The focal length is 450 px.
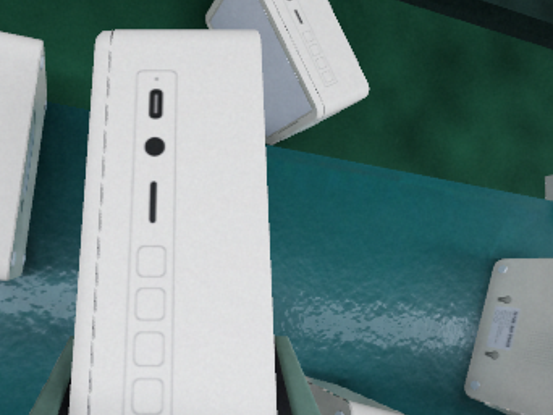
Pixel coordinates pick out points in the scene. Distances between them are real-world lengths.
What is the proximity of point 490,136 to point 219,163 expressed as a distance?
0.52 meters

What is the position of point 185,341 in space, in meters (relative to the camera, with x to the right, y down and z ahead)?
(-0.026, 0.035, 0.117)

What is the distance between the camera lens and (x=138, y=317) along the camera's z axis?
116mm

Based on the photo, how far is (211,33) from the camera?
143mm

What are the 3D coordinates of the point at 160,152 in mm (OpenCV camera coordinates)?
(-36, -16, 129)

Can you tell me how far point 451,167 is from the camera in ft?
1.80

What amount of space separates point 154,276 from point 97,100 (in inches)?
2.23

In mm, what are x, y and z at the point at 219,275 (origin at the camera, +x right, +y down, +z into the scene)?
(-18, 18, 123)

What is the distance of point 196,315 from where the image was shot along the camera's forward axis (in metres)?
0.12

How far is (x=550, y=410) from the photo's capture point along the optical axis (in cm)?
40.5

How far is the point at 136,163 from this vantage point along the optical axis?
12.6 centimetres

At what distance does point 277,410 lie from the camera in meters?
0.12

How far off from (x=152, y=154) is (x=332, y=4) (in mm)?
434

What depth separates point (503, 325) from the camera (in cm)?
47.1

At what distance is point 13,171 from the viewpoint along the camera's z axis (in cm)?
22.1
